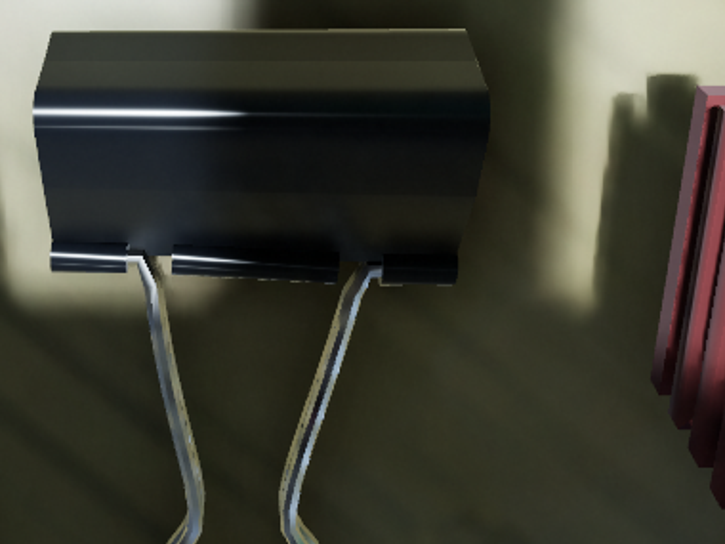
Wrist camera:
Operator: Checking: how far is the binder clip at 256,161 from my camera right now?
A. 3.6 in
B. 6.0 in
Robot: A
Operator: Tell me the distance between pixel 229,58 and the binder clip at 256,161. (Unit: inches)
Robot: 0.3 in
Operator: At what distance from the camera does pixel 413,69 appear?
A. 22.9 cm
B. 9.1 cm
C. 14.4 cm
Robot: B
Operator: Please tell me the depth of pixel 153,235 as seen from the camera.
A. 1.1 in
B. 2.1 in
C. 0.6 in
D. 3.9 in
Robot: D
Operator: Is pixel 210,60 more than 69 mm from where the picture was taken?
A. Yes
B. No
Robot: A
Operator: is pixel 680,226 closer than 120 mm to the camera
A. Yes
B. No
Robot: A
